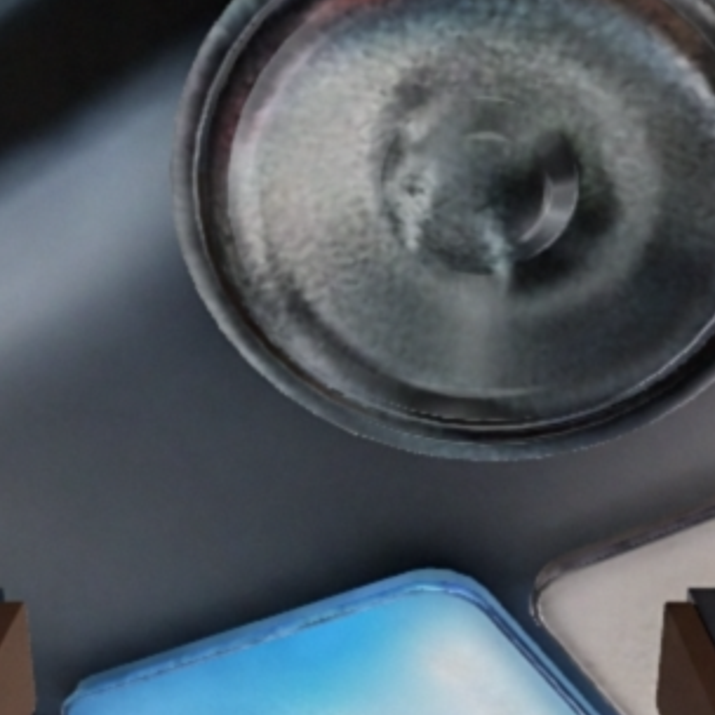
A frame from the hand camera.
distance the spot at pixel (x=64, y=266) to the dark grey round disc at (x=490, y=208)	64 millimetres
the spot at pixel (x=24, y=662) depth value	119 millimetres
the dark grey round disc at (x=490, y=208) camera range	85 millimetres
